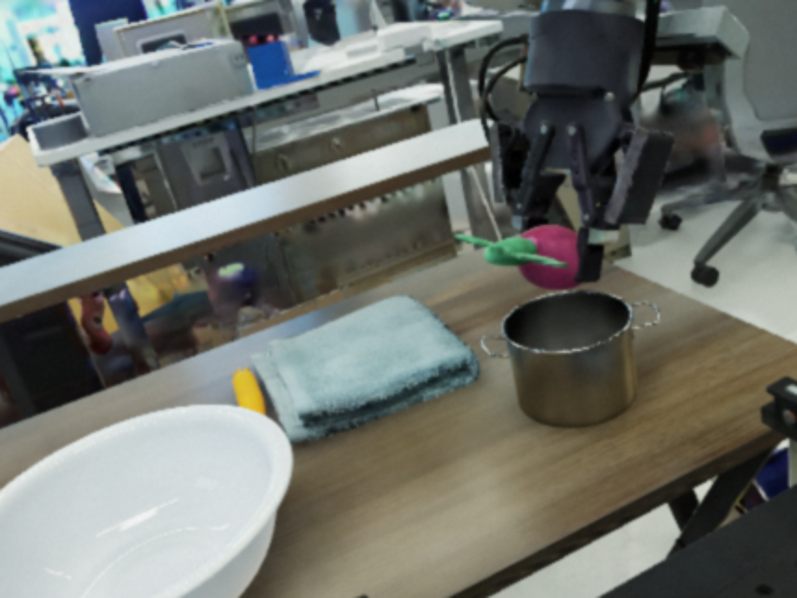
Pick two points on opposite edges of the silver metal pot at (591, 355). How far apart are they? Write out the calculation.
Real size ≈ 11.3 cm
Edges: (485, 336), (637, 374)
Apparent size = √((637 − 485)² + (374 − 336)²) = 157 px
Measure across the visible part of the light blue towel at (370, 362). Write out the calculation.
Real size ≈ 16.8 cm
Edges: (271, 399), (454, 332)
Apparent size = √((454 − 271)² + (399 − 332)²) = 195 px
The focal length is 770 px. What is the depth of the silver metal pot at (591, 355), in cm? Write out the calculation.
Depth = focal length × real size ÷ apparent size = 770 × 11.3 ÷ 157 = 55.4 cm
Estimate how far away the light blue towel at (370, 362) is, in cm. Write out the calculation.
Depth = focal length × real size ÷ apparent size = 770 × 16.8 ÷ 195 = 66.3 cm
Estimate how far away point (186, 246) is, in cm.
71.5
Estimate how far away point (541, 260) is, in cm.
47.4
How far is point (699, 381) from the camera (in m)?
0.574
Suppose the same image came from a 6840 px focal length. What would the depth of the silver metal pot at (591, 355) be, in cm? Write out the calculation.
Depth = focal length × real size ÷ apparent size = 6840 × 11.3 ÷ 157 = 492.3 cm
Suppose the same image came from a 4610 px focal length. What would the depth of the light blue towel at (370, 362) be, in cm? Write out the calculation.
Depth = focal length × real size ÷ apparent size = 4610 × 16.8 ÷ 195 = 397.2 cm
